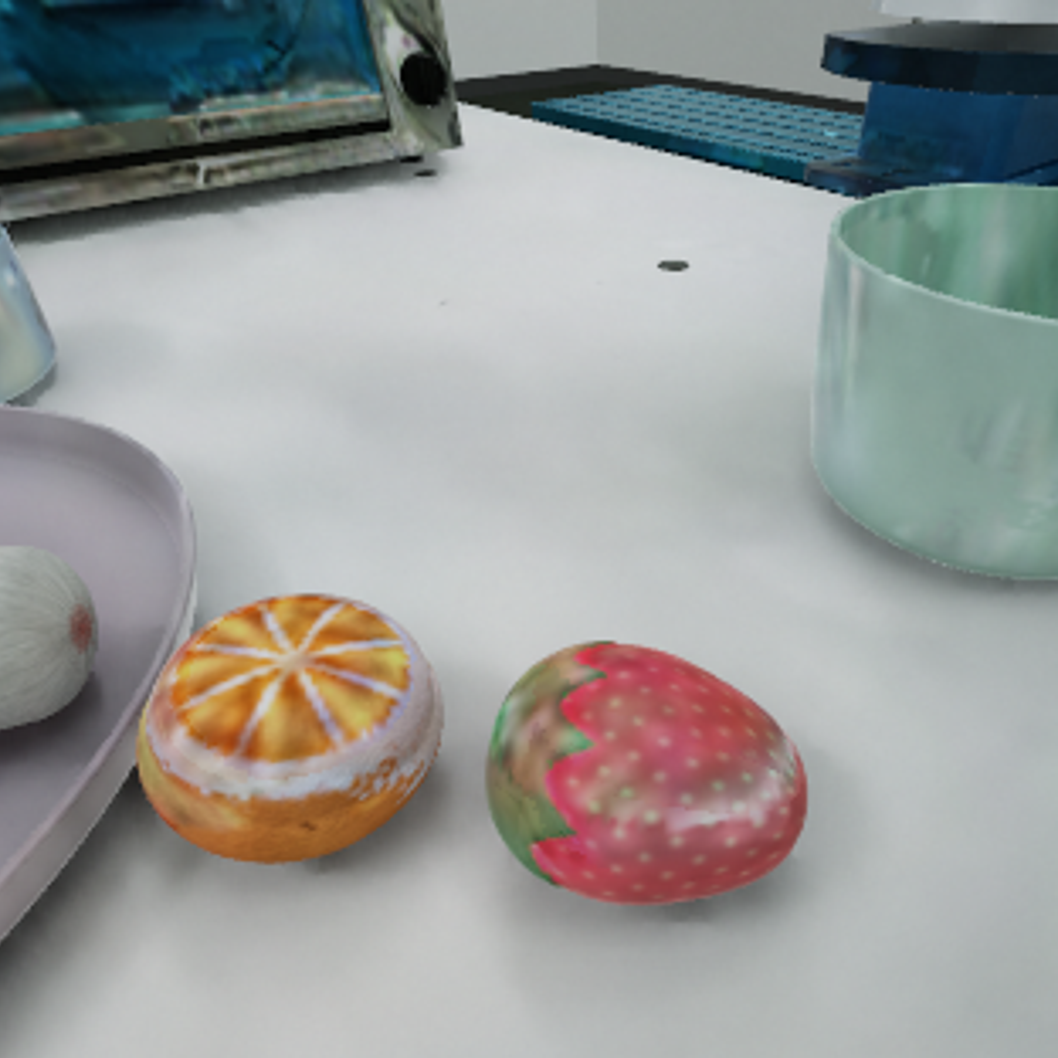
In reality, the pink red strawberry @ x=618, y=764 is 5.8 cm wide.
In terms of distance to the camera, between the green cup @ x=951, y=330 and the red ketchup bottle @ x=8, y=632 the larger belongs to the green cup.
